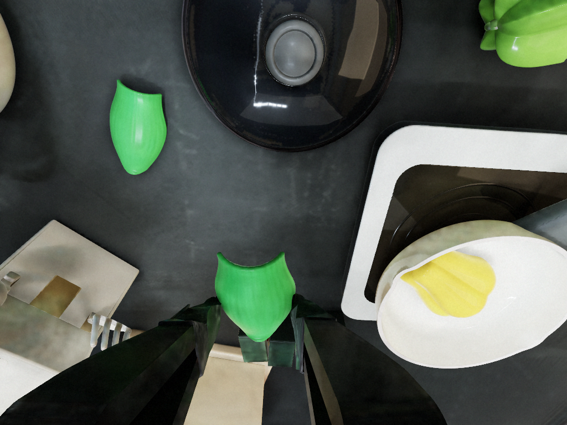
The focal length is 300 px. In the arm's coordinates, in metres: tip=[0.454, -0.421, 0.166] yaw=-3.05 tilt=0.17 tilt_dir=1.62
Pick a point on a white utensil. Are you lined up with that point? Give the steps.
White utensil: pixel (96, 318)
Going straight down, the gripper lands at: (268, 196)
Gap right in the picture ≈ -0.092 m
Gap up in the picture ≈ -0.032 m
Picture right, in the arm's axes = (cos(yaw), sin(yaw)) = (cos(-3.05), sin(-3.05)) = (-0.996, -0.091)
Picture up, in the arm's axes = (-sin(yaw), cos(yaw)) = (0.091, -0.996)
Move = gap right × picture right + gap up × picture up = -0.092 × (-0.996, -0.091) + (-0.032) × (0.091, -0.996) = (0.089, 0.040) m
New position = tip + move = (0.454, -0.421) + (0.089, 0.040) = (0.543, -0.381) m
Distance to move = √(0.089² + 0.040²) = 0.098 m
Lined up (within 0.02 m)? 0.098 ≥ 0.02, so no
